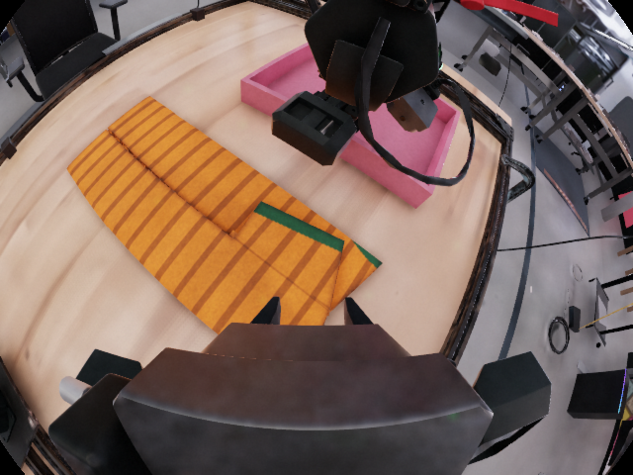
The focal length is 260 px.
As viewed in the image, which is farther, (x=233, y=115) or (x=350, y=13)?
(x=233, y=115)

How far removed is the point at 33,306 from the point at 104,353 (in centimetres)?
27.7

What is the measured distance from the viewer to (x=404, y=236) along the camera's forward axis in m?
0.30

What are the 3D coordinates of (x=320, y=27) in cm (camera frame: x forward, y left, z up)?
(8.9, -0.2, 9.4)

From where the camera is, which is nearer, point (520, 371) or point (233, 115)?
point (520, 371)

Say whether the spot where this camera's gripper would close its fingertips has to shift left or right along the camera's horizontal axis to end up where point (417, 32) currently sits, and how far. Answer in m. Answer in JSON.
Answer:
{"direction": "right", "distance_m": 0.044}

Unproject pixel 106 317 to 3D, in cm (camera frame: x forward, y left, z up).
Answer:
(19.5, 21.5, -8.1)

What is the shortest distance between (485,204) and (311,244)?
0.984 feet

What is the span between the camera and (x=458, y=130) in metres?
0.41

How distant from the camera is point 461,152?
38.4 cm

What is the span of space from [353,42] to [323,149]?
9.3 cm

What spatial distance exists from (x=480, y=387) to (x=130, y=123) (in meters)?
0.42

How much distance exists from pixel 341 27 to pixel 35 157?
48.2cm

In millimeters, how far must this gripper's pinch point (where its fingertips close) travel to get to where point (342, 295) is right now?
101

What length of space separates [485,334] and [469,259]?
1.22m

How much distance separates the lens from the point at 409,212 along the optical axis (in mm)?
311

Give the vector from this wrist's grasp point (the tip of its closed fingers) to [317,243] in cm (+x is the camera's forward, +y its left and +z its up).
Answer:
(10.5, -0.4, 3.4)

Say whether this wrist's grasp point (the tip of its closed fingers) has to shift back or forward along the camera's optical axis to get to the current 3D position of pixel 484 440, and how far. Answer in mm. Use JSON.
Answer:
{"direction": "back", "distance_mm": 100}

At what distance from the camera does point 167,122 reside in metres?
0.28

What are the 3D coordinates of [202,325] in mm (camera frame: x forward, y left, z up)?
(218, 108, -82)

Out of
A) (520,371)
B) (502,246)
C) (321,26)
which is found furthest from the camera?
(502,246)

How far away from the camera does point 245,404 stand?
20mm

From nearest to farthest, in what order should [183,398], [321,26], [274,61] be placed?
[183,398] < [321,26] < [274,61]

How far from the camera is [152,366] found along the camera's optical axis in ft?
0.08

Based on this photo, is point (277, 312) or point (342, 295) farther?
point (342, 295)

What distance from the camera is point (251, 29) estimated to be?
40.8cm

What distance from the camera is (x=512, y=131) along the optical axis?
44.1 cm
